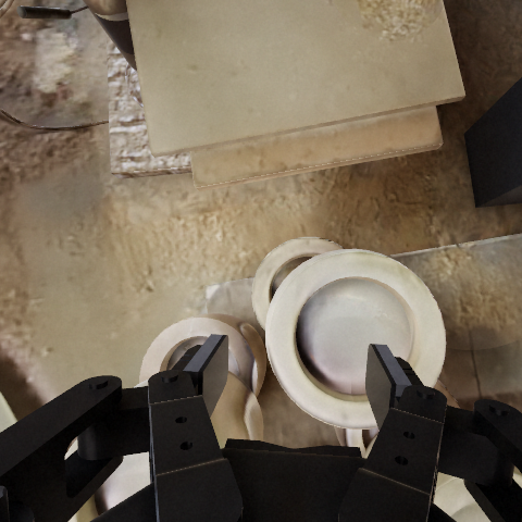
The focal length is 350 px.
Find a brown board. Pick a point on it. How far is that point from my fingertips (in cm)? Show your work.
Where the fingertips would meet: pixel (297, 362), depth ≈ 14.8 cm
Brown board: pixel (420, 123), depth ≈ 35.6 cm
Forward = object depth - fingertip depth = 35.6 - 14.8 = 20.8 cm
Right of the fingertips ≈ 12.6 cm
Down from the fingertips ≈ -18.1 cm
Straight-line distance = sqrt(forward^2 + right^2 + down^2) = sqrt(20.8^2 + 12.6^2 + (-18.1)^2) = 30.3 cm
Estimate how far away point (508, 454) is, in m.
0.085
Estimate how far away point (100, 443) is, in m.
0.097
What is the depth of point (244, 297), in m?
0.517
